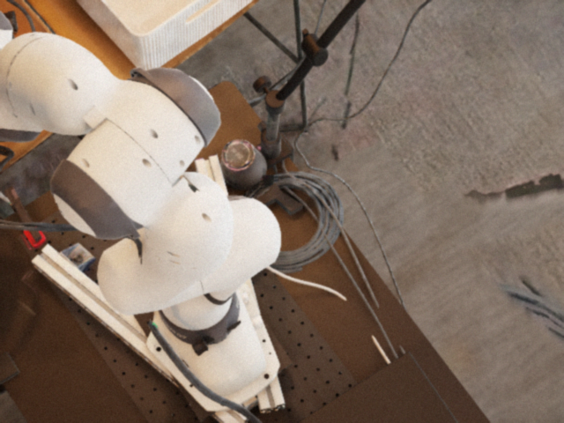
Of point (x=395, y=126) and the cup seen at (x=239, y=162), the one with the larger depth is point (x=395, y=126).
In this image, the depth of point (x=562, y=245) is roughly 3.13m.
In terms of distance to the camera, between point (x=363, y=394) and point (x=92, y=201) the larger belongs to point (x=363, y=394).
Of point (x=505, y=198) and point (x=73, y=287), the camera is farther from point (x=505, y=198).
